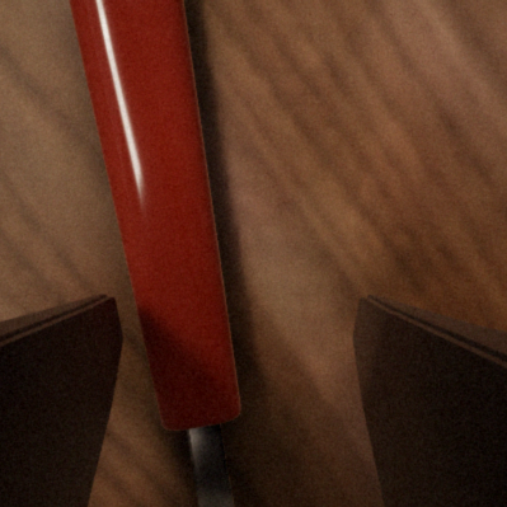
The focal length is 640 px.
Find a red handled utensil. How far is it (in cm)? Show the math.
Location: (148, 60)
Edges: (125, 259), (217, 241)
Span in pixels = √((217 - 125)² + (259 - 241)²) = 94 px
Real span ≈ 1.7 cm
Depth = focal length × real span / span in pixels = 640 × 1.7 / 94 = 11.6 cm
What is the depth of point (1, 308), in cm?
12.8
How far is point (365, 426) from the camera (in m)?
0.133
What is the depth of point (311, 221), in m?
0.128
